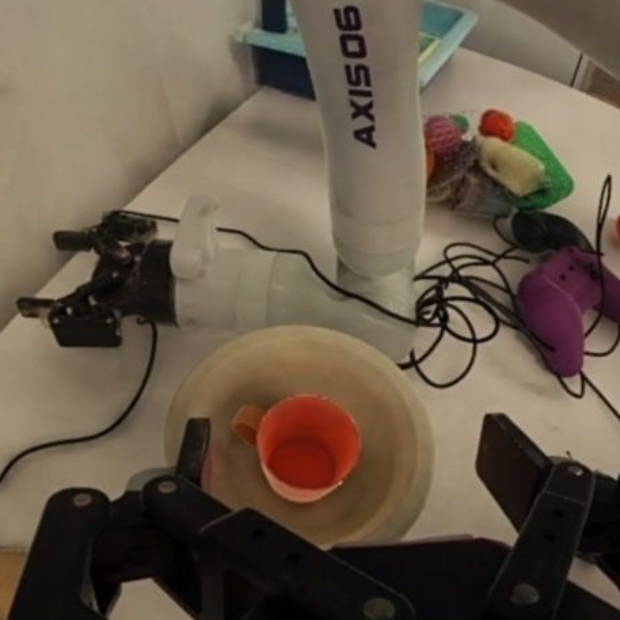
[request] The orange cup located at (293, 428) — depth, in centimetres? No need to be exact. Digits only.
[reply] 33
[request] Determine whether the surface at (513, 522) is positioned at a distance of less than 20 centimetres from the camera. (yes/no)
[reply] yes
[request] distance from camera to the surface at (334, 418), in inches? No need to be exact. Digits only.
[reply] 12
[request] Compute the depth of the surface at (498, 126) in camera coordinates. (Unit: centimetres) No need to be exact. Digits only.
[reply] 61
